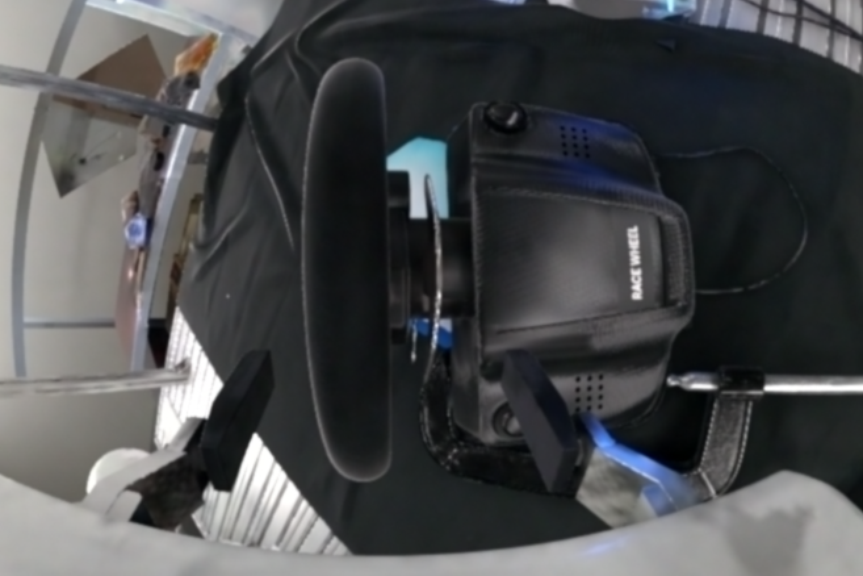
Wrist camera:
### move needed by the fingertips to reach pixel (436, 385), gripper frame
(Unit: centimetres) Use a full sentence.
In the tool frame, pixel (436, 385) is offset from the fingertips by 4.8cm right, 12.5cm down and 18.6cm forward.

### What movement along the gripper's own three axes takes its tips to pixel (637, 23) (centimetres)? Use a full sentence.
My fingers reach pixel (637, 23) once I move 23.1cm right, 22.4cm up and 19.1cm forward.

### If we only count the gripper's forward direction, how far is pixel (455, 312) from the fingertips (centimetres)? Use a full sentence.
Along where the gripper points, the separation between its tips and pixel (455, 312) is 11.0cm.

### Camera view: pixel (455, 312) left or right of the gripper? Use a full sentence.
With respect to the fingers, pixel (455, 312) is located on the right.

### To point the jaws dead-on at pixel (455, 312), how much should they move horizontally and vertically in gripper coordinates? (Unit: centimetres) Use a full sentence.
Aligning the claw with pixel (455, 312) in the gripper's own frame takes 4.5cm right and 2.3cm down.

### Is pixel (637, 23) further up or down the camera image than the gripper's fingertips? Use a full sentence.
Pixel (637, 23) is further up in the camera image.

